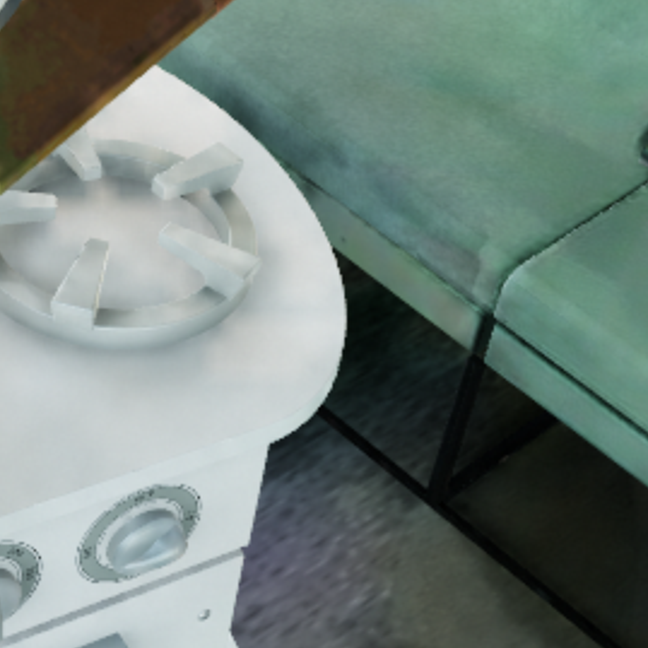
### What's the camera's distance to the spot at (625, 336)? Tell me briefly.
Roughly 2014 mm from the viewpoint.

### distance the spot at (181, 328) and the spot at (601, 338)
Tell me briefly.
Around 1311 mm, point to point.

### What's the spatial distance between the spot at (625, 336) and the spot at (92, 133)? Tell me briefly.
Roughly 1247 mm in a straight line.

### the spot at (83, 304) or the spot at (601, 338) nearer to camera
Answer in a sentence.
The spot at (83, 304) is nearer the lens.

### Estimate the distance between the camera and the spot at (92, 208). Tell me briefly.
820 mm, roughly.

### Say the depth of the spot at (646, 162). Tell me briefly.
Approximately 2245 mm.

